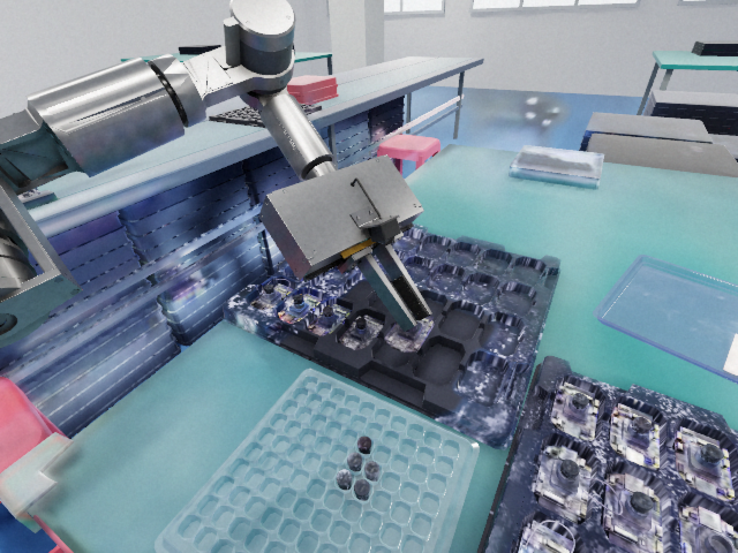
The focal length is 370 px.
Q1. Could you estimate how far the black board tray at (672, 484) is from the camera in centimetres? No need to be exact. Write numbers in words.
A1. thirty-two centimetres

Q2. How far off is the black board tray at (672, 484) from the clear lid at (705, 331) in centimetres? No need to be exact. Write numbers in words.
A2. twenty-seven centimetres

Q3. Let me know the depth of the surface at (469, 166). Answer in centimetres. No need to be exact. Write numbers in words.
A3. one hundred four centimetres

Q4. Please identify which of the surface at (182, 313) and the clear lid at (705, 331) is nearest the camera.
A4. the clear lid at (705, 331)

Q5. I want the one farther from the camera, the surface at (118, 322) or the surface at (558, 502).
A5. the surface at (118, 322)

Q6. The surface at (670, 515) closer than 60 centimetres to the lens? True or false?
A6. true

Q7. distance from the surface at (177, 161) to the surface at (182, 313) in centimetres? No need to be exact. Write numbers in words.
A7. sixty-four centimetres

